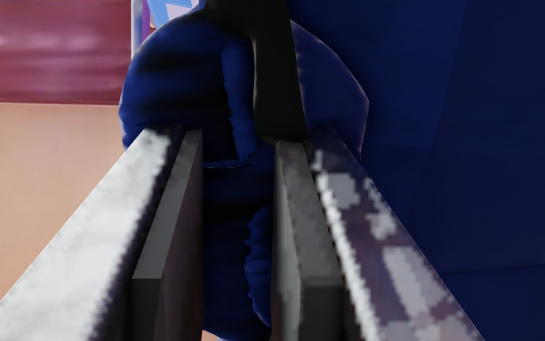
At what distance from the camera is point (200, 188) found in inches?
2.95

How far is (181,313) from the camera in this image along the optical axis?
2.13 inches

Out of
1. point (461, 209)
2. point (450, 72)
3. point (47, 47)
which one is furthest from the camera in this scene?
point (47, 47)

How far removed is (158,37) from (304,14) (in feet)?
0.066

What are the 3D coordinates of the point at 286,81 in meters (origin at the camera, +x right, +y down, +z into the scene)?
(0.002, -0.011, 0.073)

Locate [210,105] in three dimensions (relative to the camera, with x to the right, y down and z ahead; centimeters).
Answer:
(-0.8, -0.9, 7.8)

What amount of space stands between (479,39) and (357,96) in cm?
2.1

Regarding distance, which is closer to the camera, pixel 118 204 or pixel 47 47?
pixel 118 204

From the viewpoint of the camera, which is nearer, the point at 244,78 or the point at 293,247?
the point at 293,247

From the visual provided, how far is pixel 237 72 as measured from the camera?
0.255ft

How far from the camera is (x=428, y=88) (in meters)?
0.087

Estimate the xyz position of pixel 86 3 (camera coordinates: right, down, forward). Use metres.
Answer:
(-0.112, -0.100, 0.357)

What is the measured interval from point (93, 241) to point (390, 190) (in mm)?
67

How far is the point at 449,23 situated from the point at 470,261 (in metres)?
0.059

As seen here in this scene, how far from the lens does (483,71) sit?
0.087m

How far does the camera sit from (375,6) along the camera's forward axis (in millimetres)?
81

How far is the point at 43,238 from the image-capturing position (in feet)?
1.184

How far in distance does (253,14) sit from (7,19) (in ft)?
1.079

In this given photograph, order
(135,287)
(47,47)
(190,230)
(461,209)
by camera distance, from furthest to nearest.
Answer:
1. (47,47)
2. (461,209)
3. (190,230)
4. (135,287)

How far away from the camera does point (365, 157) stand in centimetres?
9.6

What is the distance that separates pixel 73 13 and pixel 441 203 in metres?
0.309

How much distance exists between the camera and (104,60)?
35.5cm

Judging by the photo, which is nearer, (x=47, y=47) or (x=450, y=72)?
(x=450, y=72)
